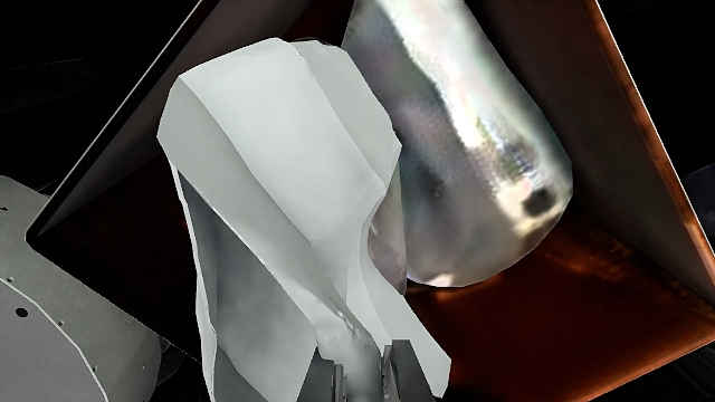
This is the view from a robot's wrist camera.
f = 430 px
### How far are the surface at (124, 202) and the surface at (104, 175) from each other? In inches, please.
2 in.

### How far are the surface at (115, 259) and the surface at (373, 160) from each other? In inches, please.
6 in.

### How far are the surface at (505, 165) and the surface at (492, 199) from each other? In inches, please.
1 in.

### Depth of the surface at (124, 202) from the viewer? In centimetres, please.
25 cm.

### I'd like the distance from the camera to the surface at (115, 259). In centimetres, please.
21 cm.

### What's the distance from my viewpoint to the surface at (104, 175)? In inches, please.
8 in.

